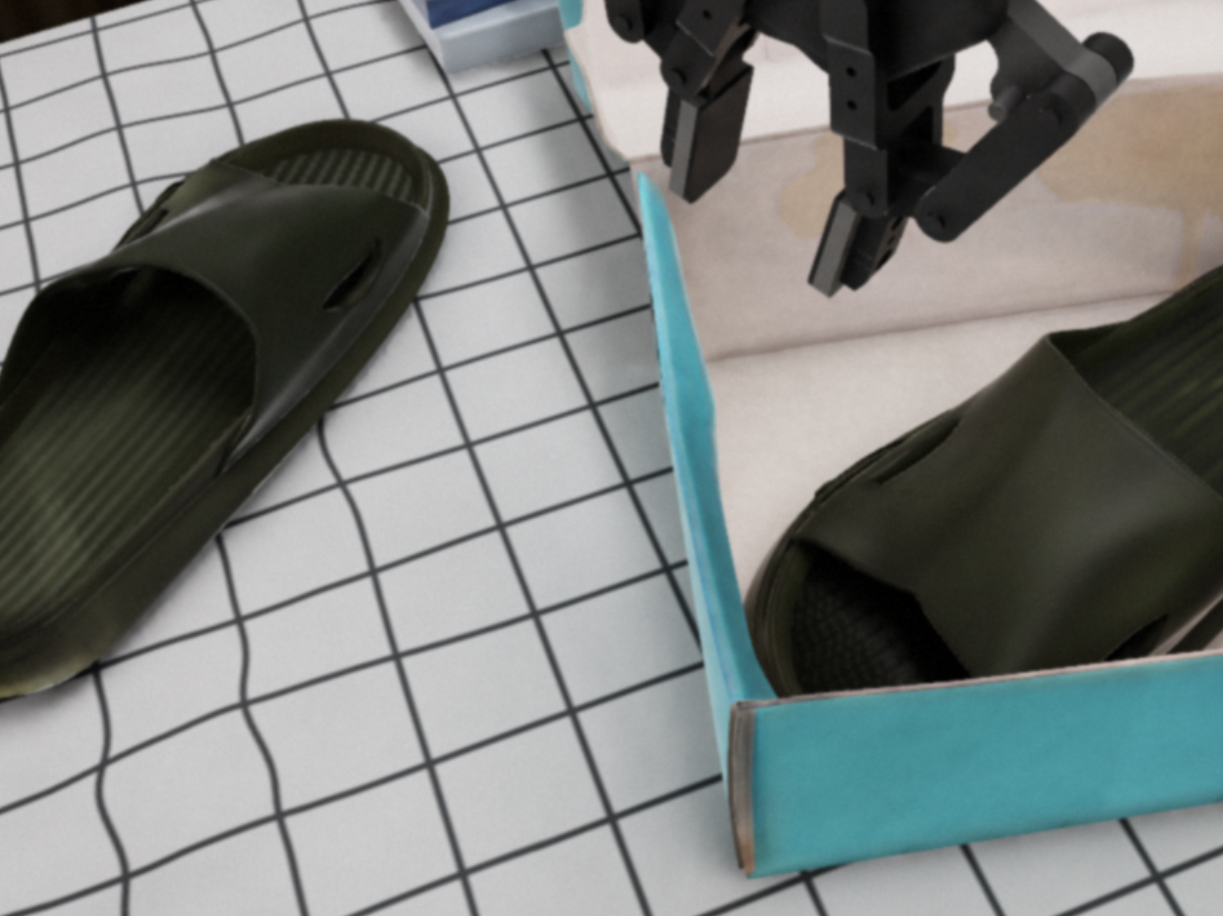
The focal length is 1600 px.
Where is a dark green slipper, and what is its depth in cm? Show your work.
Pixel: (159, 467)
Edge pixels: (28, 304), (246, 500)
Size in the image = sqrt((246 - 28)^2 + (500 - 304)^2) = 293 px
Real size ≈ 10.8 cm
Depth = focal length * real size / size in the image = 1600 * 10.8 / 293 = 59.0 cm
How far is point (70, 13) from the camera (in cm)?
88.9
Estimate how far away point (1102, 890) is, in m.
0.47
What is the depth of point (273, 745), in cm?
50.9
